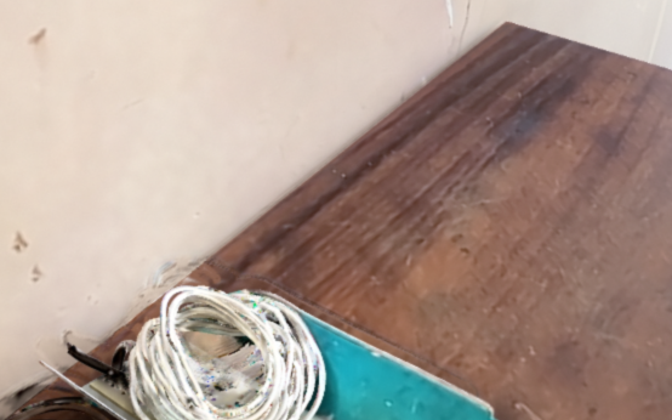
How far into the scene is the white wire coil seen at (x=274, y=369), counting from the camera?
~0.436 m
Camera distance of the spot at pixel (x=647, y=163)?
~0.655 m
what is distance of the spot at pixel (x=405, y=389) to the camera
~0.471 m
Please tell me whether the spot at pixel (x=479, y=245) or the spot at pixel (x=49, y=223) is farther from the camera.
The spot at pixel (x=479, y=245)
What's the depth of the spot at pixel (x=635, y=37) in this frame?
~1.241 m
